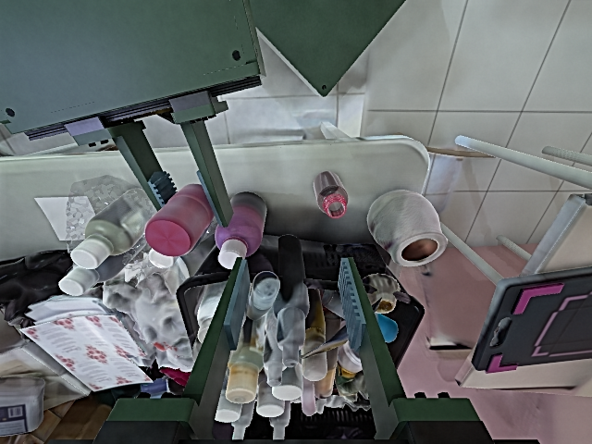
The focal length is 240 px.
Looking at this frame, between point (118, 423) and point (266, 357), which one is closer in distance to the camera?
point (118, 423)

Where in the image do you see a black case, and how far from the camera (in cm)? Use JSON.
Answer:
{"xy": [529, 303], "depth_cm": 39.7}

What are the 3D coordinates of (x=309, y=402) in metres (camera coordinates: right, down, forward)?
(0.022, 0.291, 0.379)

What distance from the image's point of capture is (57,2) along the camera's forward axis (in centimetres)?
11.1

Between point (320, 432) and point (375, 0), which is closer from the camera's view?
point (320, 432)

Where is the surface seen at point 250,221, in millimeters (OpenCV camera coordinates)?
(-59, -1, 301)

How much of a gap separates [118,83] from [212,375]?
15.4 centimetres

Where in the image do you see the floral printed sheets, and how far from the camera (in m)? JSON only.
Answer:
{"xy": [92, 338], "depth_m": 0.435}

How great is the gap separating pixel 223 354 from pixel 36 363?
667 millimetres

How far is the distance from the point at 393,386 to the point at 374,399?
0.054ft

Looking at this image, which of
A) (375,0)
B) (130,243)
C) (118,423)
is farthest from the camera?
(375,0)

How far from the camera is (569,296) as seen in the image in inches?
15.37

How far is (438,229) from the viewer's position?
0.289 meters

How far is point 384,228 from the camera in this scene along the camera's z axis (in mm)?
317

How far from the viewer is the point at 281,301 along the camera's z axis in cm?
28.1

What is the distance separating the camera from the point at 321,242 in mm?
426

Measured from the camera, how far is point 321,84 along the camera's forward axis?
2.252 ft

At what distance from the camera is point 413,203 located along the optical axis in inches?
12.68

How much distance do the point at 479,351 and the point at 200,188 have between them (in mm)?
604
